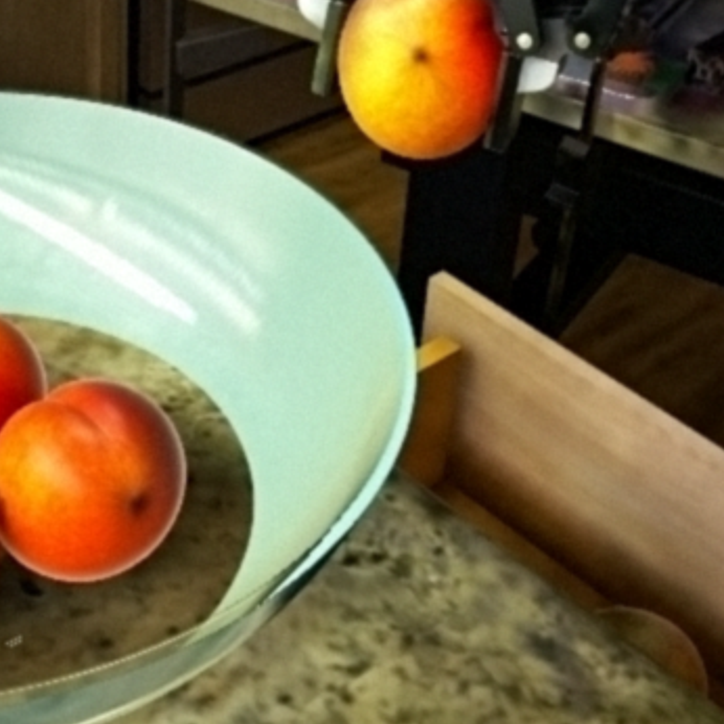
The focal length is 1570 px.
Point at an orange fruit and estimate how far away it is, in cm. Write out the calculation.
Position in the image: (409, 40)
Endpoints: (339, 43), (497, 77)
Apparent size = sqrt((497 - 339)^2 + (77 - 43)^2) = 162 px
Actual size: about 5.6 cm
Distance = focal length * actual size / apparent size = 1570 * 5.6 / 162 = 54.3 cm
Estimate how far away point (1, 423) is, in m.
0.514
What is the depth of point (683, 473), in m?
0.715
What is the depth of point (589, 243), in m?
1.554
